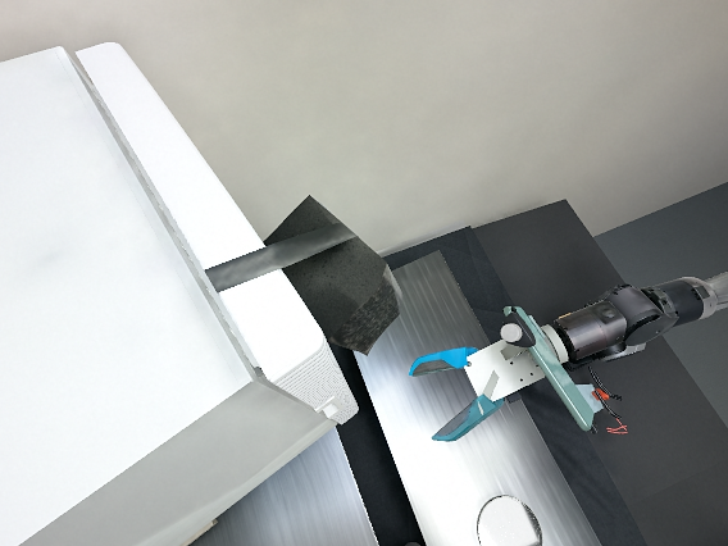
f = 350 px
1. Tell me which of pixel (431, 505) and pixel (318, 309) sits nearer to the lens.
pixel (318, 309)
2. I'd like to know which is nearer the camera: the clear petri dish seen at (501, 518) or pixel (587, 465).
the clear petri dish seen at (501, 518)
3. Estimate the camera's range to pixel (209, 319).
203 mm
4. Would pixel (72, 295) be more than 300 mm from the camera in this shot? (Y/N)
N
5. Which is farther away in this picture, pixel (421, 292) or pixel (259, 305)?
pixel (421, 292)
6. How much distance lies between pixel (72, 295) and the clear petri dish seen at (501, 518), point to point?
638 mm
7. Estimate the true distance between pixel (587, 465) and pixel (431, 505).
391 mm
